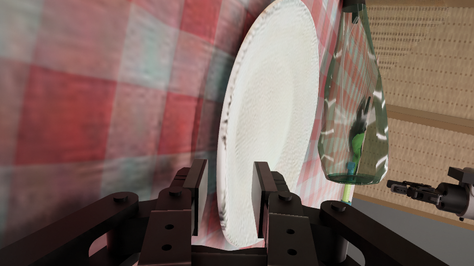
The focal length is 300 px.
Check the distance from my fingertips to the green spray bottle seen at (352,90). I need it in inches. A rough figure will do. 11 in
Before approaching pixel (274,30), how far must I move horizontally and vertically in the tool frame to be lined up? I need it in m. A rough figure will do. 0.03 m right, then 0.08 m up
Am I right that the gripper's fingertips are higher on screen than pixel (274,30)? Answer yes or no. no
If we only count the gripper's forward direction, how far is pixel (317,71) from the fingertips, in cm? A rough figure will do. 18 cm
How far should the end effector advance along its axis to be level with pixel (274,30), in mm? 87 mm
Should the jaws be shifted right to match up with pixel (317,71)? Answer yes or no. yes
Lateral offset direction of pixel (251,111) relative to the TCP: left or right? right
